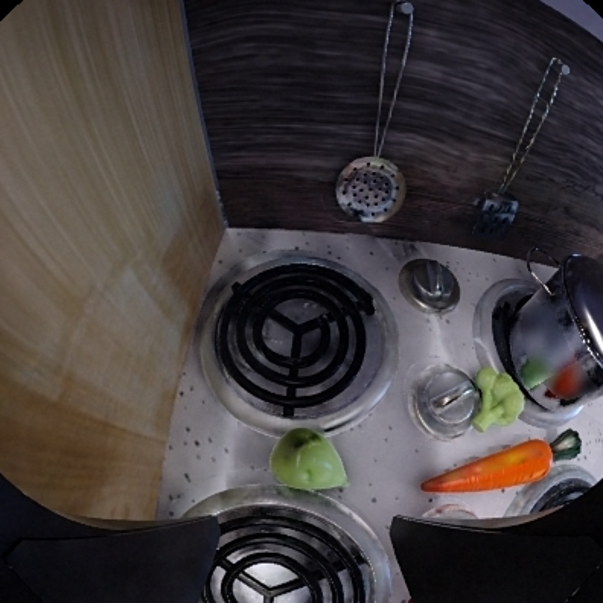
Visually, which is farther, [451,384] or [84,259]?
[451,384]

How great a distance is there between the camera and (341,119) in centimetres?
16.9

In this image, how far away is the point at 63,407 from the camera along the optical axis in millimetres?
77

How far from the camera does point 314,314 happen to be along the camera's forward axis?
20.2cm

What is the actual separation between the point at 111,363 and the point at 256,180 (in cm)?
16.9

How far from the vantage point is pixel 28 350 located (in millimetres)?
64

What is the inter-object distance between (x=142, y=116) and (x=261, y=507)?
213mm

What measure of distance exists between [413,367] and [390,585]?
0.141 metres

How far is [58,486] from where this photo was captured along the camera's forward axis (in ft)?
0.216

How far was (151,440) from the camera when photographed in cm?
14.0

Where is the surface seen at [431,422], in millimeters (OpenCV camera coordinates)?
(81, 74, 159)

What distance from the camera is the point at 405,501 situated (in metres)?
0.137

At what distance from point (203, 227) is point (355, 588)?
0.826ft

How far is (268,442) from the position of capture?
6.32 inches

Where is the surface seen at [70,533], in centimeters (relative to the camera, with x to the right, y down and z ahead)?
(-3.6, 3.5, 2.5)

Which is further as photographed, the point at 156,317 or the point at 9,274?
the point at 156,317
